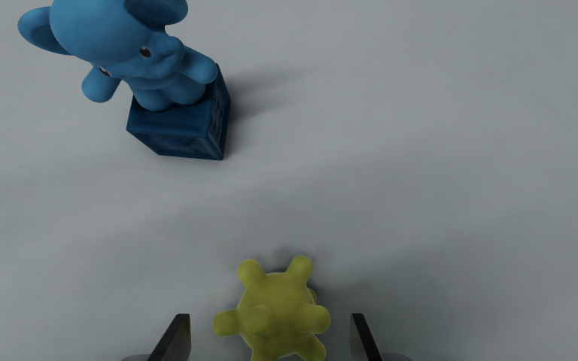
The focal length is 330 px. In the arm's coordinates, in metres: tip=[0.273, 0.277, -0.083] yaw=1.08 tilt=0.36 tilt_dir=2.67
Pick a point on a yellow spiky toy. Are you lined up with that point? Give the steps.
Yellow spiky toy: at (284, 318)
Where the gripper would land: (272, 318)
Error right in the image ~ 0.006 m
Error up in the image ~ -0.001 m
Image right, in the arm's axes = (cos(yaw), sin(yaw)) = (cos(1.08), sin(1.08)) = (0.471, 0.882)
Image up, in the arm's axes = (-sin(yaw), cos(yaw)) = (-0.882, 0.471)
Move = error right * image right + error up * image up = 0.006 * (0.471, 0.882) + (-0.001) * (-0.882, 0.471) = (0.004, 0.005) m
Goal = tip + move = (0.273, 0.277) + (0.004, 0.005) = (0.277, 0.282) m
Length of the move = sqrt(0.004**2 + 0.005**2) = 0.006 m
Lined up (within 0.02 m)? 0.006 < 0.02, so yes
